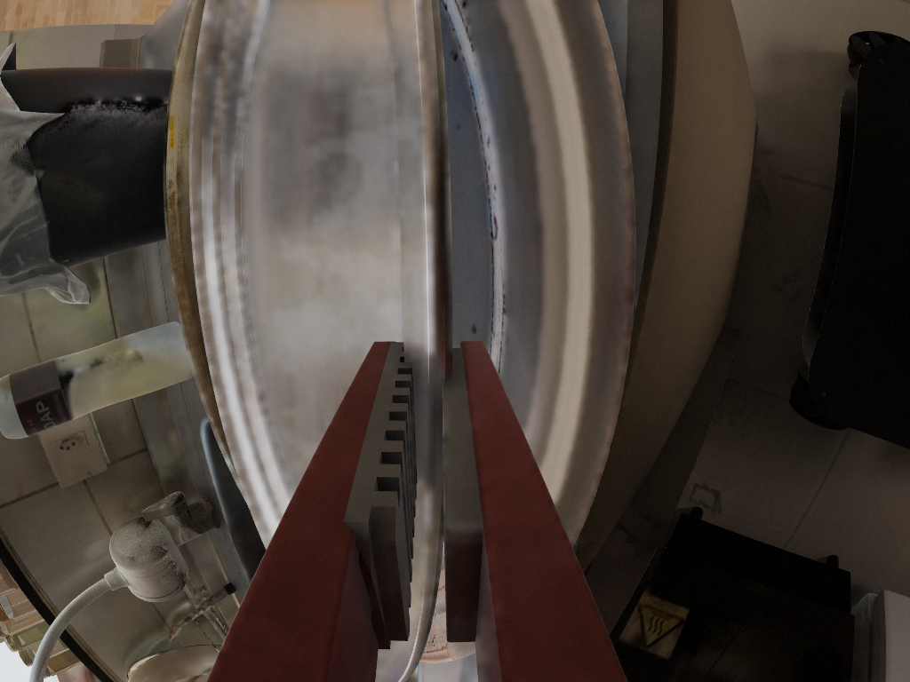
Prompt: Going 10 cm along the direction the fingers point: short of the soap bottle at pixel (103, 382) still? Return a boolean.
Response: true

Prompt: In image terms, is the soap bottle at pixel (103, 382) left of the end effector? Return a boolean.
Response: true

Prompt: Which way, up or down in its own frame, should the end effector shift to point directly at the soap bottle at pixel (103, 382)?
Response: down

